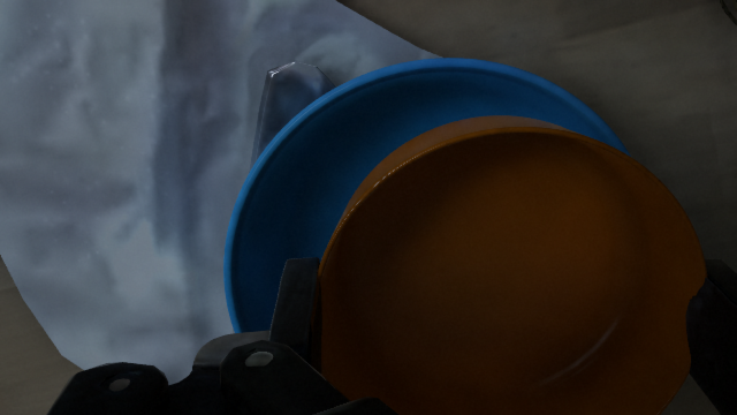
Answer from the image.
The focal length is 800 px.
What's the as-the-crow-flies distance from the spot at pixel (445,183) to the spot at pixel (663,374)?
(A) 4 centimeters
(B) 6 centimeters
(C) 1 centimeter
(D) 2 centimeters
(B) 6 centimeters
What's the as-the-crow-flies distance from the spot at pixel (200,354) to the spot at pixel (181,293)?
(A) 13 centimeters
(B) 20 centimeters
(A) 13 centimeters
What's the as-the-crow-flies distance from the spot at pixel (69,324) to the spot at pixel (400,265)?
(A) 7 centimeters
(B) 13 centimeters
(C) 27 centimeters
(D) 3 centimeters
(B) 13 centimeters
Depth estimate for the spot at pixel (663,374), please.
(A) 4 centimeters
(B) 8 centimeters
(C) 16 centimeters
(C) 16 centimeters
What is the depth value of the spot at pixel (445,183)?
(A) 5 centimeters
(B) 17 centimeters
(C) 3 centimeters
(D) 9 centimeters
(B) 17 centimeters
